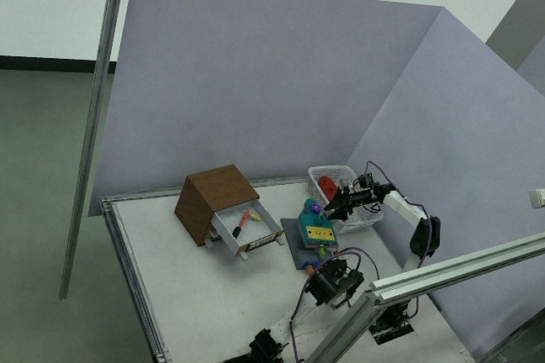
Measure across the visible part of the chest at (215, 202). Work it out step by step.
True size ~ 35.9 cm
Opposite edges: (194, 173), (250, 251)
Apparent size = sqrt((250 - 194)**2 + (251 - 173)**2) = 96 px
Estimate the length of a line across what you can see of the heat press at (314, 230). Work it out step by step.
True size ~ 19.9 cm
Opposite edges: (286, 240), (332, 224)
Apparent size = sqrt((332 - 286)**2 + (240 - 224)**2) = 49 px
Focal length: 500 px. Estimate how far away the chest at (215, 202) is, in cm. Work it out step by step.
Depth = focal length * true size / apparent size = 500 * 35.9 / 96 = 187.0 cm
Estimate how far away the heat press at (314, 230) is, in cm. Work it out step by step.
Depth = focal length * true size / apparent size = 500 * 19.9 / 49 = 203.1 cm
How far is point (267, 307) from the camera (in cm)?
179.9
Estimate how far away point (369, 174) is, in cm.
194.6
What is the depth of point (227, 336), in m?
1.66
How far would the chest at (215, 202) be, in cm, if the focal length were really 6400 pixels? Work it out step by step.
Depth = focal length * true size / apparent size = 6400 * 35.9 / 96 = 2393.3 cm
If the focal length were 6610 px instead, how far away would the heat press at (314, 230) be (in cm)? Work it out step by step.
Depth = focal length * true size / apparent size = 6610 * 19.9 / 49 = 2684.5 cm
